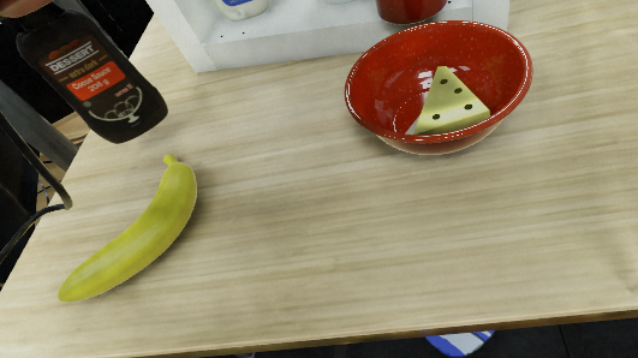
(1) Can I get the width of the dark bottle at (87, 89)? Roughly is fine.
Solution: Around 7 centimetres.
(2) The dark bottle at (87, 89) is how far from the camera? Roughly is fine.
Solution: Around 38 centimetres.
